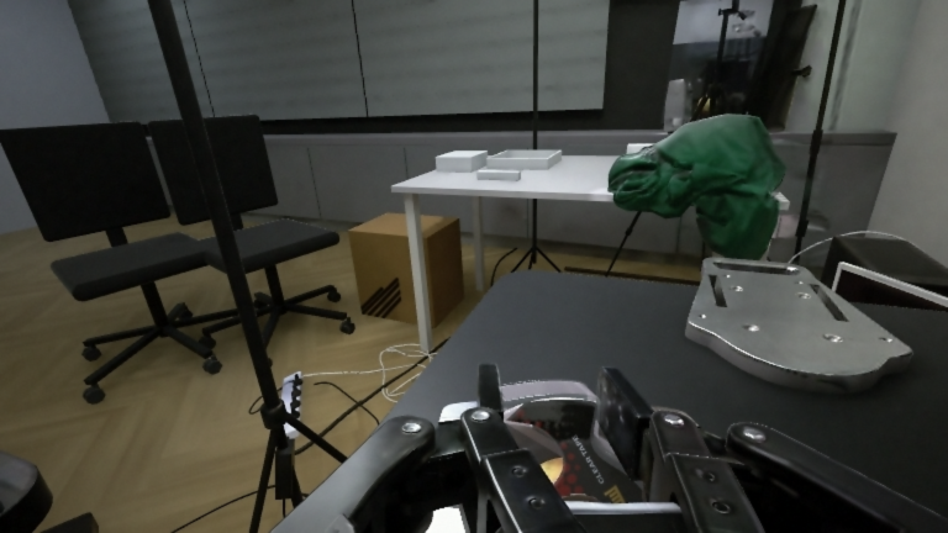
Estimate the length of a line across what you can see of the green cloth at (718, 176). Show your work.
Physical size ≈ 42.0 cm
Edge pixels: (651, 145), (780, 205)
Size in the image = √((780 − 651)² + (205 − 145)²) = 142 px
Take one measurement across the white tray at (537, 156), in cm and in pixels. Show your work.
Physical size ≈ 32.6 cm
Edge pixels: (486, 160), (560, 160)
Size in the image = 560 − 486 = 74 px
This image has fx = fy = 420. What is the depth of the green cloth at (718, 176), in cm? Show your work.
Depth = focal length × physical size / size in the image = 420 × 42.0 / 142 = 124.2 cm
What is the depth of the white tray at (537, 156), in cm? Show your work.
Depth = focal length × physical size / size in the image = 420 × 32.6 / 74 = 185.0 cm
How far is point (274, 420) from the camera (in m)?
0.728
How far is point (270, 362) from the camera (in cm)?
175.0
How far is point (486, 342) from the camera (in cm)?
48.0
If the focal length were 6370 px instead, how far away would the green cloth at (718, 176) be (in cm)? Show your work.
Depth = focal length × physical size / size in the image = 6370 × 42.0 / 142 = 1884.1 cm
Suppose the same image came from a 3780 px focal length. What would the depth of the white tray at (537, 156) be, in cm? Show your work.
Depth = focal length × physical size / size in the image = 3780 × 32.6 / 74 = 1665.2 cm
